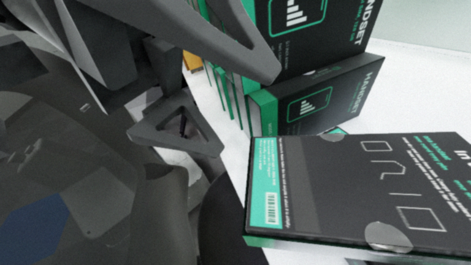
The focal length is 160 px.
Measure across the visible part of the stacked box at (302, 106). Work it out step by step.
Real size ≈ 20.4 cm
Edges: (251, 125), (374, 81)
Apparent size = √((374 - 251)² + (125 - 81)²) = 131 px
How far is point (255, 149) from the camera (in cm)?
17.6
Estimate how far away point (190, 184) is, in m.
0.809
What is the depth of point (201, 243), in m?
0.415
